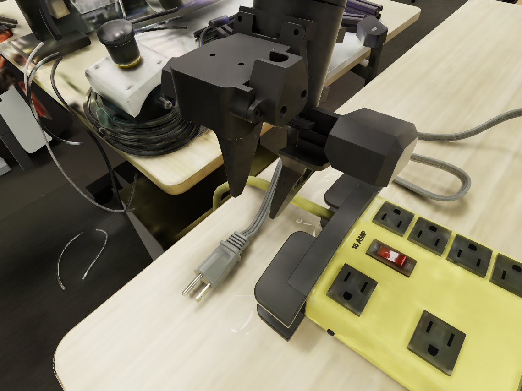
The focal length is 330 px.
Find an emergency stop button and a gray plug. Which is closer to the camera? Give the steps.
Emergency stop button: pixel (122, 90), depth ≈ 37.5 cm
Gray plug: pixel (214, 269), depth ≈ 26.9 cm
Comparison: 26.9 < 37.5
Closer: gray plug
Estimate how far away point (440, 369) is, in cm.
19.3
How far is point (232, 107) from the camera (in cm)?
15.8
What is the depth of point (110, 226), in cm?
134.1
